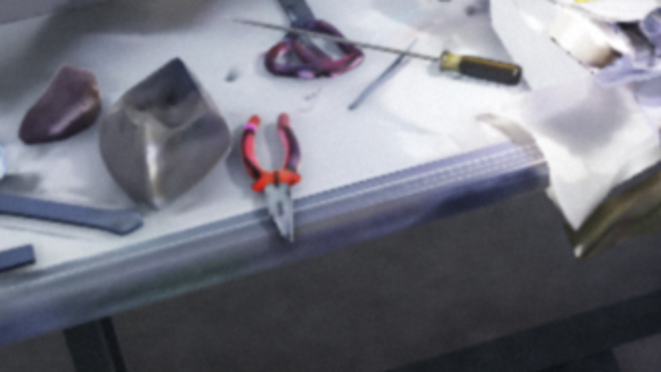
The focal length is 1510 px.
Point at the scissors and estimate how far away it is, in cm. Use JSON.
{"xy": [327, 66], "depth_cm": 174.6}
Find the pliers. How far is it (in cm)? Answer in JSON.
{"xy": [271, 184], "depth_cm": 159.0}
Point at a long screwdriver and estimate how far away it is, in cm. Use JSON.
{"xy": [494, 70], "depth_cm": 171.1}
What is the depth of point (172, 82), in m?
1.675
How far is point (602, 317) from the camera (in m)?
2.253
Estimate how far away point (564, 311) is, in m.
2.474
